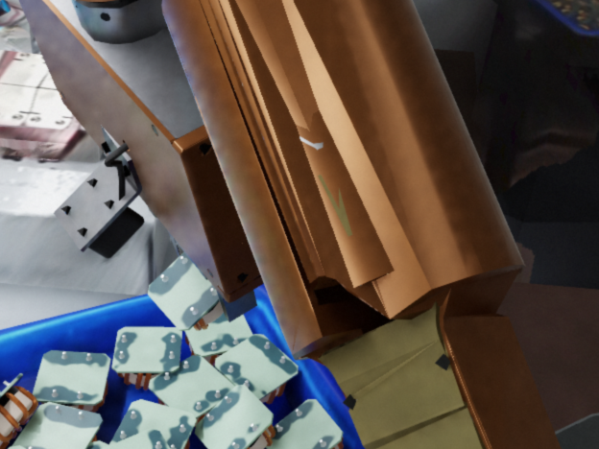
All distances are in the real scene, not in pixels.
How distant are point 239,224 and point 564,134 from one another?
1.311m

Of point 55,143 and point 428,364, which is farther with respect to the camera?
point 55,143

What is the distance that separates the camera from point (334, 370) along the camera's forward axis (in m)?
0.229

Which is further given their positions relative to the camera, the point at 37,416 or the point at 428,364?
the point at 37,416

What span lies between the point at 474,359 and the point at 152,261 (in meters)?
0.406

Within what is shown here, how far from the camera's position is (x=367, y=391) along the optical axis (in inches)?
8.82

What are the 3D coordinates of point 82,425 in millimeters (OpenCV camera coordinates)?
(-110, 102, 508)

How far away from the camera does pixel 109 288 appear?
0.615m

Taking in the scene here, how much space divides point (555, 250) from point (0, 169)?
1.295 m

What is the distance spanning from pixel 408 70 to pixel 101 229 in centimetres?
22.1

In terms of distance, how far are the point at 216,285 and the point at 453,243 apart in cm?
18.7

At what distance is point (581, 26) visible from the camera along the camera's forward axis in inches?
58.34

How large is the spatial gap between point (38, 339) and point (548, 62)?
1174 mm

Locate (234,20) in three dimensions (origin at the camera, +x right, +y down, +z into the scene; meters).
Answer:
(-0.014, -0.046, 0.226)

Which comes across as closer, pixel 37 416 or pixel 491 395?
pixel 491 395

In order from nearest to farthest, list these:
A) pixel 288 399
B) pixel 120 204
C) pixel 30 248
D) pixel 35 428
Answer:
pixel 120 204 → pixel 35 428 → pixel 288 399 → pixel 30 248

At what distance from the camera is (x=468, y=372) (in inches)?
8.36

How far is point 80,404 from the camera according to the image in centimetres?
52.4

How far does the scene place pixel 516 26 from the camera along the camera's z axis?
5.283 ft

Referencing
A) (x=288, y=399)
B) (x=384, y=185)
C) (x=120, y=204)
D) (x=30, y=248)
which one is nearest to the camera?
(x=384, y=185)

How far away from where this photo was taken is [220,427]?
517 millimetres

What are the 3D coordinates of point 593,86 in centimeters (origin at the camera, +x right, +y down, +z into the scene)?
(45.5, -21.3, 152.7)

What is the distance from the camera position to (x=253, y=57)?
22.4 cm
